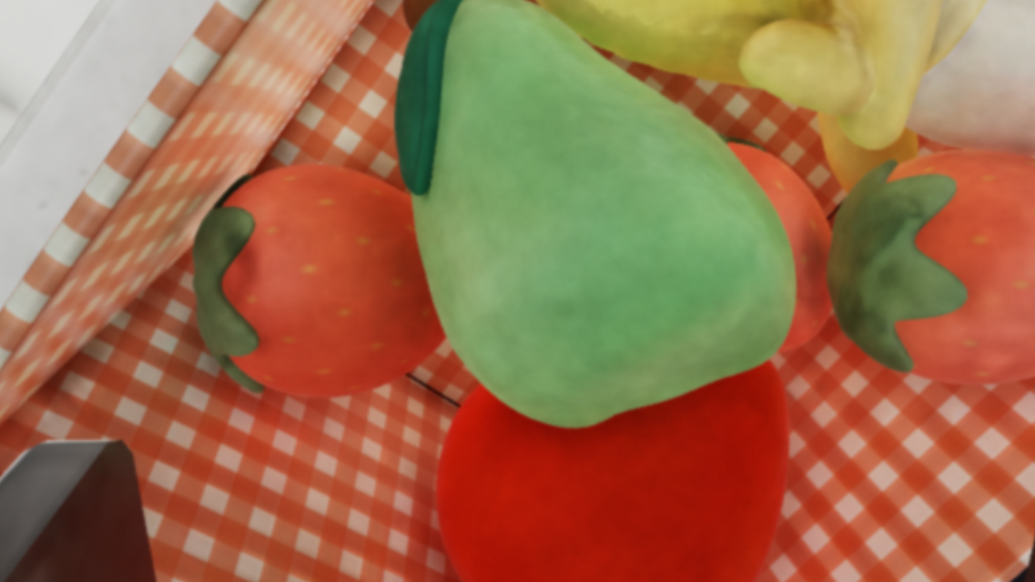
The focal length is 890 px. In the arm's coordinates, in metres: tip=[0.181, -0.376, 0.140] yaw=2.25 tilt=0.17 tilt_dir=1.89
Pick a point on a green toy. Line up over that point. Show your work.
Green toy: pixel (497, 115)
Going straight down, the gripper lands at: (498, 230)
Gap right in the picture ≈ 0.001 m
Gap up in the picture ≈ 0.016 m
Picture right, in the arm's axes = (cos(yaw), sin(yaw)) = (cos(2.25), sin(2.25)) = (-0.628, 0.778)
Picture up, in the arm's axes = (-sin(yaw), cos(yaw)) = (-0.778, -0.628)
Move = gap right × picture right + gap up × picture up = 0.001 × (-0.628, 0.778) + 0.016 × (-0.778, -0.628) = (-0.013, -0.009) m
Target = tip + move = (0.181, -0.376) + (-0.013, -0.009) = (0.168, -0.385) m
Length of the move = √((-0.013)² + (-0.009)²) = 0.016 m
Lined up before moving (within 0.02 m)? 0.016 < 0.02, so yes
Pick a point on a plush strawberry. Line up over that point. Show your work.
Plush strawberry: pixel (303, 253)
Going straight down, the gripper lands at: (498, 230)
Gap right in the picture ≈ -0.034 m
Gap up in the picture ≈ -0.018 m
Picture right, in the arm's axes = (cos(yaw), sin(yaw)) = (cos(2.25), sin(2.25)) = (-0.628, 0.778)
Picture up, in the arm's axes = (-sin(yaw), cos(yaw)) = (-0.778, -0.628)
Move = gap right × picture right + gap up × picture up = -0.034 × (-0.628, 0.778) + (-0.018) × (-0.778, -0.628) = (0.035, -0.015) m
Target = tip + move = (0.181, -0.376) + (0.035, -0.015) = (0.216, -0.391) m
Length of the move = √(0.035² + (-0.015)²) = 0.038 m
Lined up before moving (within 0.02 m)? 0.038 ≥ 0.02, so no
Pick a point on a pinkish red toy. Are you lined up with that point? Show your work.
Pinkish red toy: pixel (1018, 281)
Going straight down, the gripper lands at: (498, 230)
Gap right in the picture ≈ 0.089 m
Gap up in the picture ≈ -0.015 m
Picture right, in the arm's axes = (cos(yaw), sin(yaw)) = (cos(2.25), sin(2.25)) = (-0.628, 0.778)
Picture up, in the arm's axes = (-sin(yaw), cos(yaw)) = (-0.778, -0.628)
Move = gap right × picture right + gap up × picture up = 0.089 × (-0.628, 0.778) + (-0.015) × (-0.778, -0.628) = (-0.044, 0.079) m
Target = tip + move = (0.181, -0.376) + (-0.044, 0.079) = (0.137, -0.297) m
Length of the move = √((-0.044)² + 0.079²) = 0.090 m
Lined up (within 0.02 m)? 0.090 ≥ 0.02, so no
